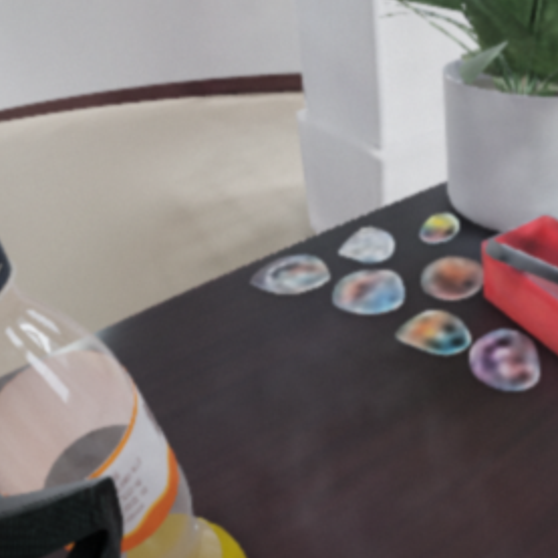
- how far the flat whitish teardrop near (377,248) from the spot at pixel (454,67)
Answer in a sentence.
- A string stretched from the flat whitish teardrop near (377,248) to the spot at pixel (454,67) would measure 21.1cm.
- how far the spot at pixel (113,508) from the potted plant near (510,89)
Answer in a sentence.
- A string stretched from the spot at pixel (113,508) to the potted plant near (510,89) would measure 49.7cm.
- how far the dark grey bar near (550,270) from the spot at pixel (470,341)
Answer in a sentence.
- A string stretched from the dark grey bar near (550,270) to the spot at pixel (470,341) would measure 8.5cm.
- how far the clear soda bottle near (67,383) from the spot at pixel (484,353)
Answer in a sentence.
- A string stretched from the clear soda bottle near (67,383) to the spot at pixel (484,353) would measure 31.1cm.
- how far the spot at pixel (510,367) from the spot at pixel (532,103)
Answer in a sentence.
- A string stretched from the spot at pixel (510,367) to the spot at pixel (532,103) would measure 22.1cm.
